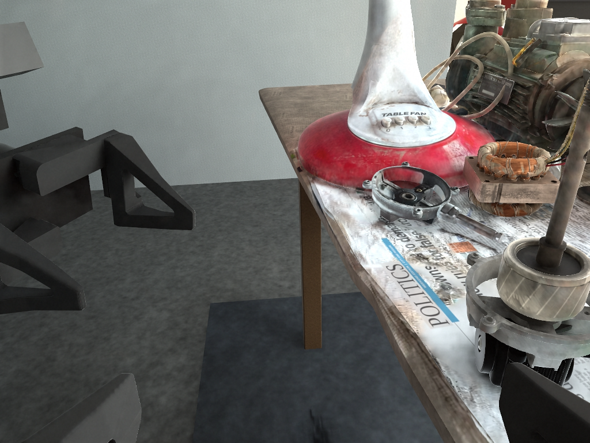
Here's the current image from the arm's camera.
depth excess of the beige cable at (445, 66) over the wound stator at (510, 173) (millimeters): 262
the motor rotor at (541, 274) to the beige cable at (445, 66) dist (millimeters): 550
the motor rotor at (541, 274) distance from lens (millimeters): 237
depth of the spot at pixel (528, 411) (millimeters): 96
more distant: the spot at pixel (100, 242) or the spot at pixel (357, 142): spot at pixel (100, 242)
